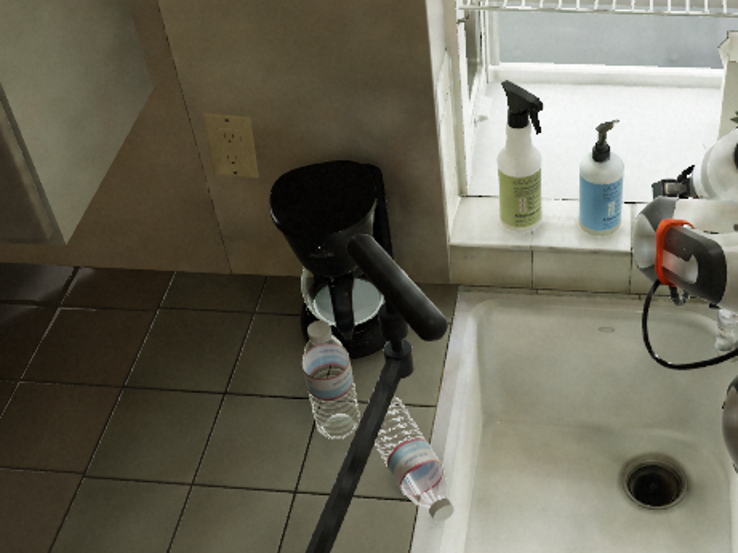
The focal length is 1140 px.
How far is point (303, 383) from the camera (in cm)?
165.5
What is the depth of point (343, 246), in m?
1.53
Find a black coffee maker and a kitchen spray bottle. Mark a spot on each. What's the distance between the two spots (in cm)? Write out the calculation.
Black coffee maker: pixel (338, 196), depth ~ 155.2 cm
Kitchen spray bottle: pixel (517, 172), depth ~ 164.9 cm
Gap in the image plane ~ 25.1 cm
Depth gap = 164.9 - 155.2 = 9.7 cm
Distance = sqrt(gap in the image plane**2 + depth gap**2) = sqrt(25.1**2 + 9.7**2) = 26.9 cm
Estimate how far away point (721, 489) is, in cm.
179.3
